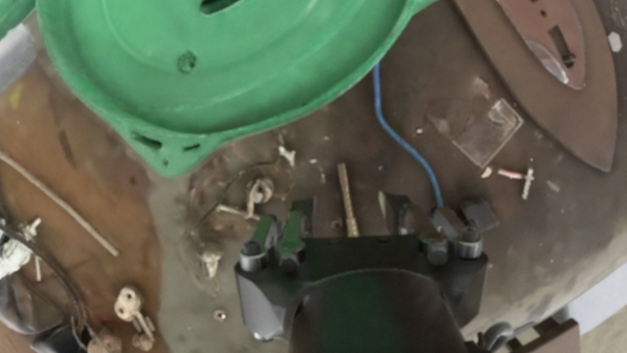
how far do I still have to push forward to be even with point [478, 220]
2.1 cm along the approach axis.
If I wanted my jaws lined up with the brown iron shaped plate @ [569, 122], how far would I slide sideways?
Around 19.7 cm to the right.
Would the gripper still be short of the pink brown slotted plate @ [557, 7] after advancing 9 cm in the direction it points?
no
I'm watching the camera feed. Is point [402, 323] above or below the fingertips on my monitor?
In the image, point [402, 323] is below the fingertips.
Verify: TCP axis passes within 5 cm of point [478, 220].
no
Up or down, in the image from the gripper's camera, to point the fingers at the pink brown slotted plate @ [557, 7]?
Should be up.
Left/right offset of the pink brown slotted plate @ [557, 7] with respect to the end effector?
18.7 cm to the right, approximately.
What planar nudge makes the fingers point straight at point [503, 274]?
14.4 cm to the right and 8.5 cm down to line up with point [503, 274].
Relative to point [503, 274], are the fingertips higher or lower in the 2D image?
In the 2D image, the fingertips appear higher than point [503, 274].
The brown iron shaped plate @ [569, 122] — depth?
Maybe 26.0 cm.
